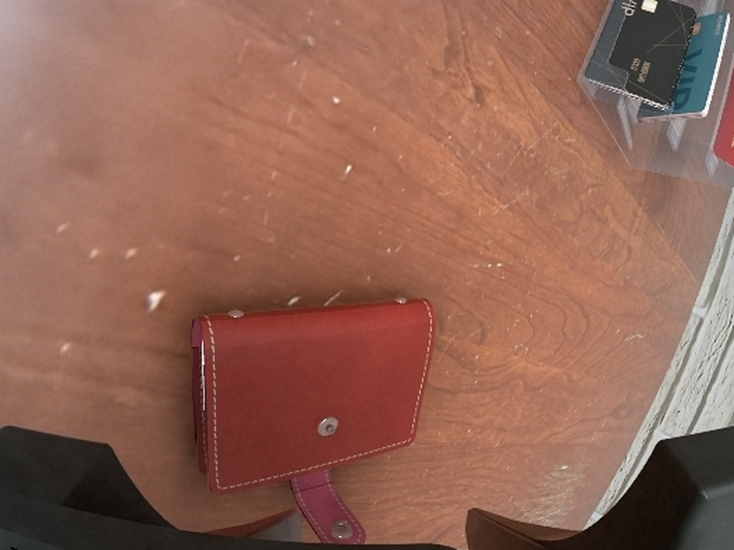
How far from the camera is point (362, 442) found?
0.208 meters

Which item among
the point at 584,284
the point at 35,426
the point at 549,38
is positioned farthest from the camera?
the point at 584,284

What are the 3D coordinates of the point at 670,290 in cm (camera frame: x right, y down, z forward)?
(32.2, 1.8, 43.8)

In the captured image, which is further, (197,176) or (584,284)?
(584,284)

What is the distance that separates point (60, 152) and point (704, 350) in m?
0.665

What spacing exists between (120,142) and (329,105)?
0.079 meters

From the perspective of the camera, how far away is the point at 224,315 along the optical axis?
16.6cm

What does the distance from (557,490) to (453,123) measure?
1.274 feet

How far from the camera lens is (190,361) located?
0.174 m

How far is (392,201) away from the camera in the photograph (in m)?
0.204

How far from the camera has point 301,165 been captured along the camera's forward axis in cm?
17.6

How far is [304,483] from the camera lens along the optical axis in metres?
0.209

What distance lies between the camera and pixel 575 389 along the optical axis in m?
0.364

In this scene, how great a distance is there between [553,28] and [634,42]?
0.062m

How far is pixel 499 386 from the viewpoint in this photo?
0.294 meters

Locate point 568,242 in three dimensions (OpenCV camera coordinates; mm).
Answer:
(131, -21, 292)

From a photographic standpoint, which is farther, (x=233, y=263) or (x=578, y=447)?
(x=578, y=447)
